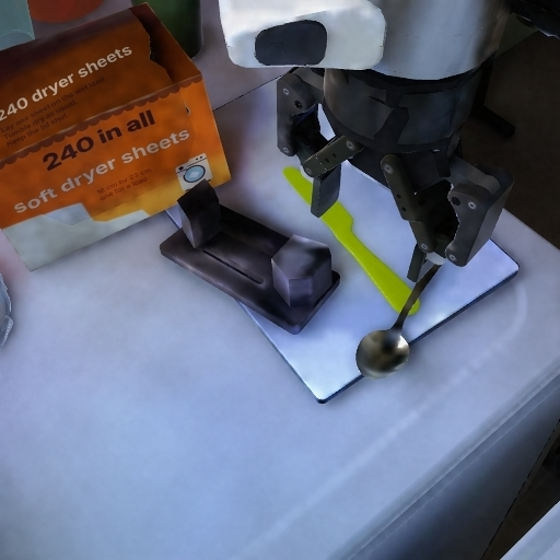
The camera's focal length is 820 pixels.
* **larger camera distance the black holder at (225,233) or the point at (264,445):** black holder at (225,233)
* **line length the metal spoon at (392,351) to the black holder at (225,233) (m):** 0.16
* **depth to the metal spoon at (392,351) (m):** 0.60
